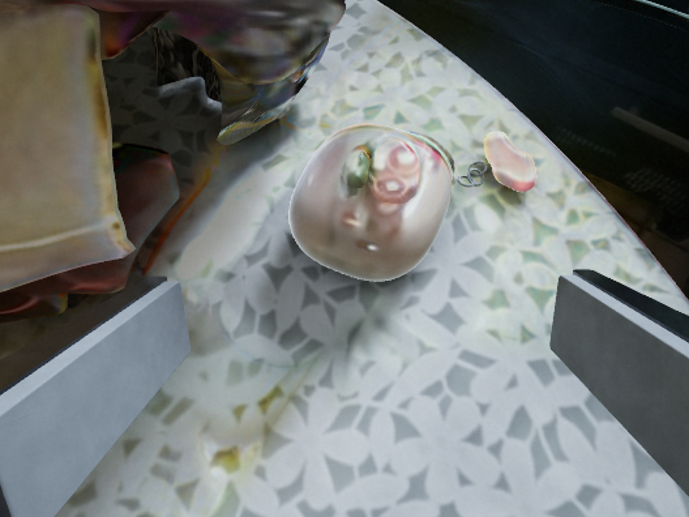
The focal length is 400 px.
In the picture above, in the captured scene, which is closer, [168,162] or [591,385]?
[591,385]

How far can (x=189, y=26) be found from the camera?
0.090 m

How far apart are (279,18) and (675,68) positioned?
2.610ft

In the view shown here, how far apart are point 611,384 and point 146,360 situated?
0.267 ft

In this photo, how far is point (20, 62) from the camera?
66mm

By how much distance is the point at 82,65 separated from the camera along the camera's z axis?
7.0 centimetres

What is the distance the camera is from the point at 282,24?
0.114m

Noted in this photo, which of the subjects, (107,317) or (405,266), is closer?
(107,317)

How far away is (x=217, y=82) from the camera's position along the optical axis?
0.179 m

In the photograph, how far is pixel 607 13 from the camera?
644mm

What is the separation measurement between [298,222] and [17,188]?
75mm

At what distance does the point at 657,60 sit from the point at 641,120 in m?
0.093

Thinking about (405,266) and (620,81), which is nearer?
(405,266)

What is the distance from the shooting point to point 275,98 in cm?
15.8

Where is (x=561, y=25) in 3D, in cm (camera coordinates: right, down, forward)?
(37.7, -40.3, 70.1)

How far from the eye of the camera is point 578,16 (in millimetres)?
674

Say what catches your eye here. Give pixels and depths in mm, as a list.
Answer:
- rounded pinkish trinket (399, 176): 125 mm
- black chair (687, 22): 197 mm

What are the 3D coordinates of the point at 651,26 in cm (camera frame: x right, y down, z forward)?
(47.2, -35.5, 61.9)
